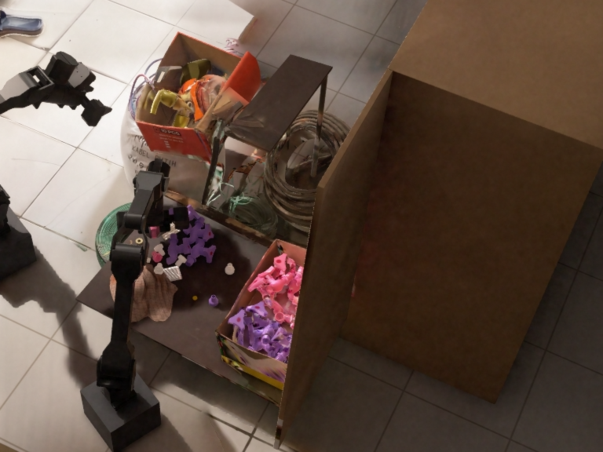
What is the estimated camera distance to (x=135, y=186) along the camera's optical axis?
2.74 metres

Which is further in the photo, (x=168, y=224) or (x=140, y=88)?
(x=140, y=88)

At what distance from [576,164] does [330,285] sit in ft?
2.03

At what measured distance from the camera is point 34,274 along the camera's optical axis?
305.1 cm

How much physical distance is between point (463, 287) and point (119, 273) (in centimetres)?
80.1

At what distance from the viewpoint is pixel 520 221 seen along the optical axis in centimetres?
233.2

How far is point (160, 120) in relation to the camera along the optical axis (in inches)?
117.79

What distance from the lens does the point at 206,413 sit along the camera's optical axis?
2.84 m

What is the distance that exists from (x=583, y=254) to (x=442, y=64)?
1.23m

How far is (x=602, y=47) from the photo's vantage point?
7.375ft

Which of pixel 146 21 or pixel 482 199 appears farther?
pixel 146 21

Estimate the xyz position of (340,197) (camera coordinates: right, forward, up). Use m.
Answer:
(0.076, 2.159, 0.056)

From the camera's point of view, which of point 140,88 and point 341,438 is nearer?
point 341,438

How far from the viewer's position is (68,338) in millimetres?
2938

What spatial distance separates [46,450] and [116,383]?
29.8cm

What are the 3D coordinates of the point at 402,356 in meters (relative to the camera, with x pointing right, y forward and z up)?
(0.267, 2.924, -0.346)

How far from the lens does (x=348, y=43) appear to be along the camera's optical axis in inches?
144.50
